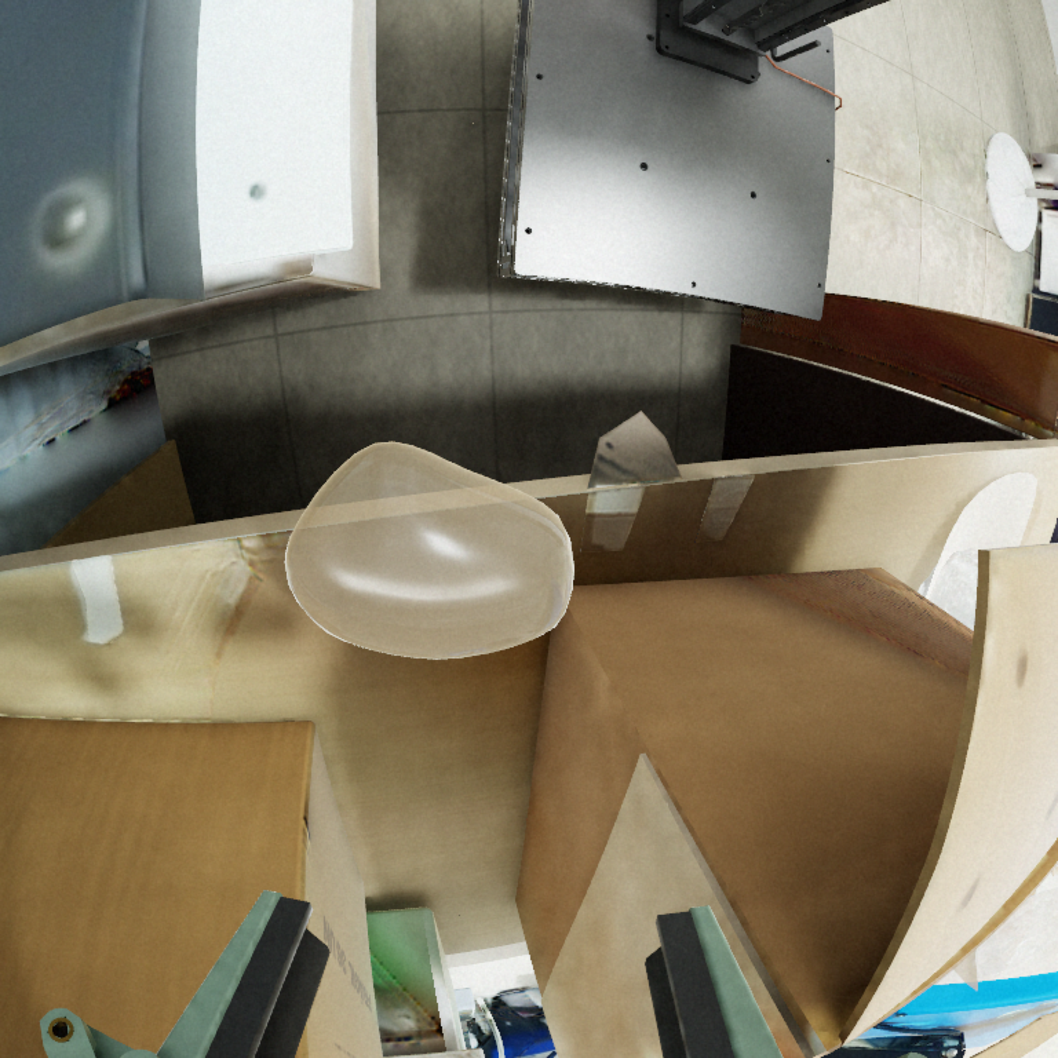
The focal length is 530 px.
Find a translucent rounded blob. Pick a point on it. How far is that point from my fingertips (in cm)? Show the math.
Where the fingertips would meet: pixel (485, 902), depth: about 10.8 cm
Translucent rounded blob: pixel (470, 536), depth: about 21.3 cm
Forward = object depth - fingertip depth = 21.3 - 10.8 = 10.5 cm
Right of the fingertips: about -1.3 cm
Down from the fingertips: about -8.8 cm
Distance = sqrt(forward^2 + right^2 + down^2) = sqrt(10.5^2 + (-1.3)^2 + (-8.8)^2) = 13.8 cm
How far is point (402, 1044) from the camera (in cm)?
26.4
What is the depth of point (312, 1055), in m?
0.12
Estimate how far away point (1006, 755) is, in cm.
7.9
